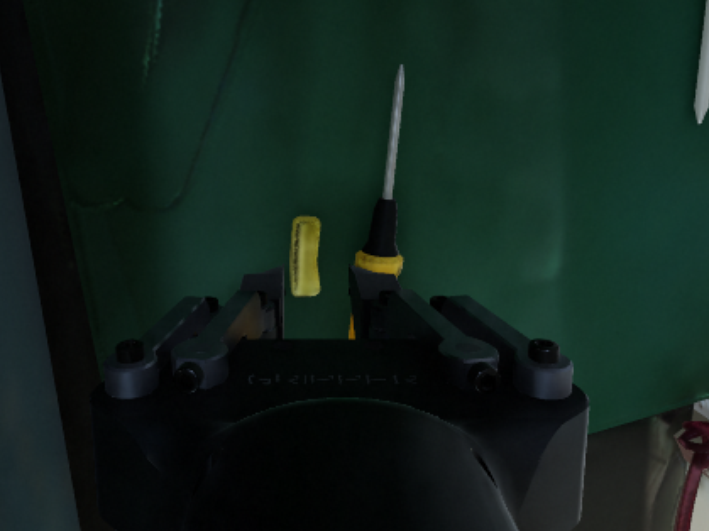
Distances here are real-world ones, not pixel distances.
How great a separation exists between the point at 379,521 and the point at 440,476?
14 mm

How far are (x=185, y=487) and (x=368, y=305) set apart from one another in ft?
0.281

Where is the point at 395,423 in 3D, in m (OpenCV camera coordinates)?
(0.005, 0.021, 0.089)

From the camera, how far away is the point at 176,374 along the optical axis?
0.378ft

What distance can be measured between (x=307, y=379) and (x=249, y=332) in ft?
0.095

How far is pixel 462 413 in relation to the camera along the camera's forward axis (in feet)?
0.382

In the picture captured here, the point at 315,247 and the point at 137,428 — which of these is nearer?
the point at 137,428

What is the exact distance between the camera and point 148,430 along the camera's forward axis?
0.353ft

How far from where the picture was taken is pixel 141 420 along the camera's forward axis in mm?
109

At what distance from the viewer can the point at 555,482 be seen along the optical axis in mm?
118

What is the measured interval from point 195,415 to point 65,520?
14.6 centimetres

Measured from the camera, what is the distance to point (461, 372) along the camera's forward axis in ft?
0.404

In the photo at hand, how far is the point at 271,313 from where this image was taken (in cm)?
16.6

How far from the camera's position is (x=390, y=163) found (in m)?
0.258

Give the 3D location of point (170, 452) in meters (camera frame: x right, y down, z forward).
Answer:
(-0.031, 0.031, 0.105)

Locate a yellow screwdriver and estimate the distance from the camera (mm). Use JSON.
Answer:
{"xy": [374, 249], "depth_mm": 264}
